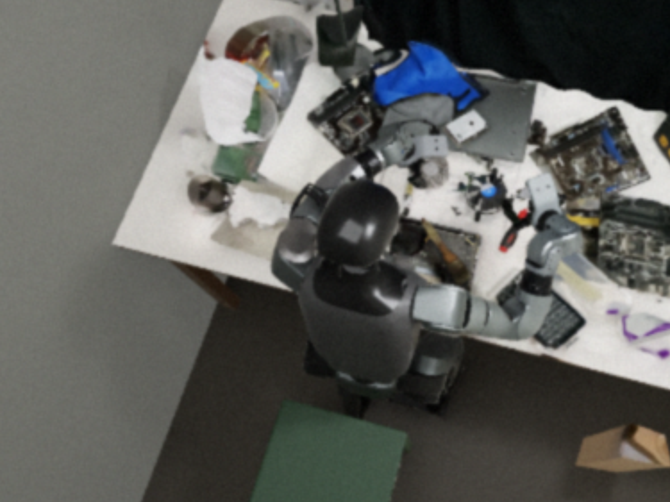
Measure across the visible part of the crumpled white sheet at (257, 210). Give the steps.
Physical span ≈ 11.1 cm
Edges: (232, 204), (280, 217)
Apparent span = √((280 - 232)² + (217 - 204)²) = 50 px
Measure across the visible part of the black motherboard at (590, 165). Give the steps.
Physical span ≈ 18.7 cm
Edges: (569, 123), (605, 192)
Apparent span = √((605 - 569)² + (192 - 123)²) = 78 px
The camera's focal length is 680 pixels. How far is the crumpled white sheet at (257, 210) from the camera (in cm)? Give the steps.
Distance from the camera = focal length · physical span / apparent span = 680 · 11.1 / 50 = 151.0 cm
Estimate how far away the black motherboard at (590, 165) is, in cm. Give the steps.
Distance from the camera = focal length · physical span / apparent span = 680 · 18.7 / 78 = 163.0 cm
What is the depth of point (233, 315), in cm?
223.3
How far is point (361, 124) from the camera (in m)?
1.624
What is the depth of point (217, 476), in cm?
205.6
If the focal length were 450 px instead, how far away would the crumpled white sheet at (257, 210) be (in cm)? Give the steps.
Distance from the camera = focal length · physical span / apparent span = 450 · 11.1 / 50 = 99.9 cm
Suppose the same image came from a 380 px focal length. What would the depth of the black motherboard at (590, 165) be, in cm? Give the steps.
Distance from the camera = focal length · physical span / apparent span = 380 · 18.7 / 78 = 91.1 cm
